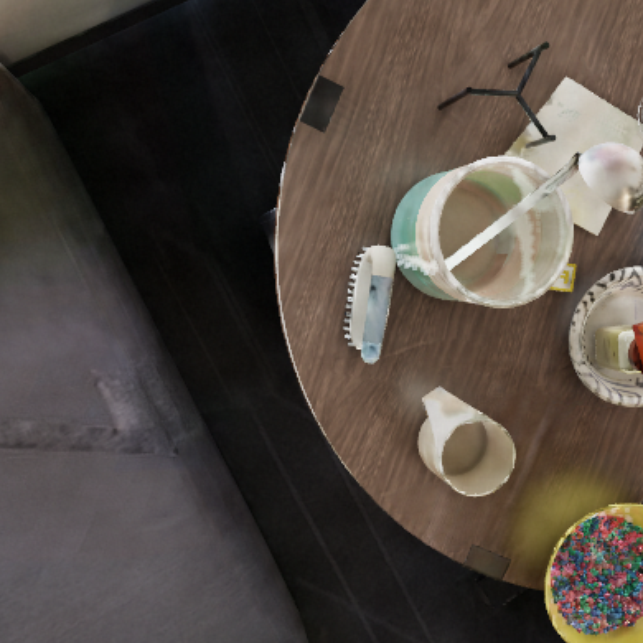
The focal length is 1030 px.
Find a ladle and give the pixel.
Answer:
(624, 165)

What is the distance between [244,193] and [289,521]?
66.8cm

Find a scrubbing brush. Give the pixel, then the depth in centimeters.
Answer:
(371, 264), 105.7 centimeters

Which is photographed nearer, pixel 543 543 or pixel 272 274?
pixel 543 543

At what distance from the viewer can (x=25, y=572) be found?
170.5 cm

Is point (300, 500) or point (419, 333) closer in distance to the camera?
point (419, 333)

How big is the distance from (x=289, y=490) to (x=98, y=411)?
549 millimetres

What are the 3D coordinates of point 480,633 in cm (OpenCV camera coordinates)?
(34.8, 68.7, 220.2)

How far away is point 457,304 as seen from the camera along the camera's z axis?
1.098 metres

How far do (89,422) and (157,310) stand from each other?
41.2cm

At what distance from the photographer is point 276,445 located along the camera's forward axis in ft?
6.950

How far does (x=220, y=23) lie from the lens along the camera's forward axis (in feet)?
6.732

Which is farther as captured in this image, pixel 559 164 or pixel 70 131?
pixel 70 131

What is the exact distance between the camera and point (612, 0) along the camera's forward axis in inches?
43.26

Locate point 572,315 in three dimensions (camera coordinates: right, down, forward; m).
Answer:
(0.275, -0.007, 1.115)

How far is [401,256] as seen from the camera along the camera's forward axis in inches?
41.04

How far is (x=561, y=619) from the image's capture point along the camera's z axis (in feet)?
3.572

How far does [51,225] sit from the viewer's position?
5.580ft

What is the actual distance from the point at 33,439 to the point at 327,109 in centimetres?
87.7
